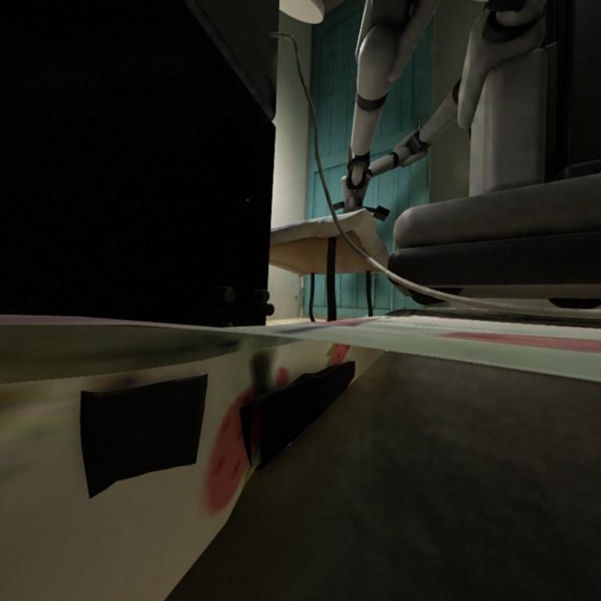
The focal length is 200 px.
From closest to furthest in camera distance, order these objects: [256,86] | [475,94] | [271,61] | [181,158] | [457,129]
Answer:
[181,158] < [256,86] < [271,61] < [475,94] < [457,129]

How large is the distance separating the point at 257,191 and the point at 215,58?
0.108m

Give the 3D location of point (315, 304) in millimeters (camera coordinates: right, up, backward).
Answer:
(99, -23, -1298)

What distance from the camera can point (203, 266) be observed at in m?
0.176

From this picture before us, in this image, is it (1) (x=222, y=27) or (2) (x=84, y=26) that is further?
(1) (x=222, y=27)

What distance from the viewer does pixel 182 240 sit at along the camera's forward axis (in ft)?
0.523

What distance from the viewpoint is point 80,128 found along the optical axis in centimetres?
10.8

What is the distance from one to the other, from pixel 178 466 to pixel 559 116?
0.788 metres

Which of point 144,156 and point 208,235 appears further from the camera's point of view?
point 208,235

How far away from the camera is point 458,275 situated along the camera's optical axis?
1.044 ft

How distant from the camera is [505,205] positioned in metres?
0.297

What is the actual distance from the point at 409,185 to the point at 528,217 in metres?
0.946

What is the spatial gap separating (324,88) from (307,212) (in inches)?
32.01

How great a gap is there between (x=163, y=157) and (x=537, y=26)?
2.426 feet

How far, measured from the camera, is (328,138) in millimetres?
1281

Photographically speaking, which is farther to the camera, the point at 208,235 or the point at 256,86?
the point at 256,86

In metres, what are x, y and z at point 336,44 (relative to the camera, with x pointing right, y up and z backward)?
(0.229, 1.645, -1.280)

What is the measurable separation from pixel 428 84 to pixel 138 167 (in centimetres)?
154.5

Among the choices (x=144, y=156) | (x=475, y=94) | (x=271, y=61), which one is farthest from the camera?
(x=475, y=94)

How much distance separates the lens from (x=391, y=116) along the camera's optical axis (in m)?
1.108

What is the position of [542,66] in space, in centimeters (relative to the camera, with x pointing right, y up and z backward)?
(47.4, 45.8, -39.0)

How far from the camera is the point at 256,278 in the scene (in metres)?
0.238

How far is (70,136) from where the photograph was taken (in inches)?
4.14
